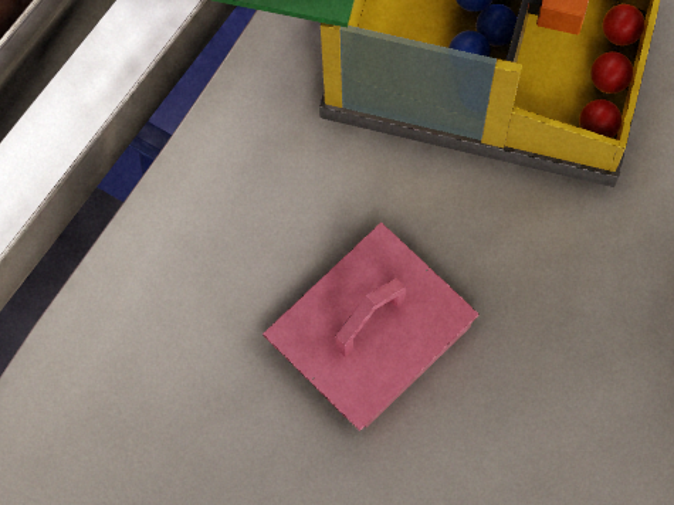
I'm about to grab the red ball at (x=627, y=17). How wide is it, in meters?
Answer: Probably around 0.017 meters.
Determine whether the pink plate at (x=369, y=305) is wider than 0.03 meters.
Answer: yes
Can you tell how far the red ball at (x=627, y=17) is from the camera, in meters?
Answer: Depth: 0.705 meters.
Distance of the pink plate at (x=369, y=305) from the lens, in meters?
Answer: It's about 0.668 meters away.
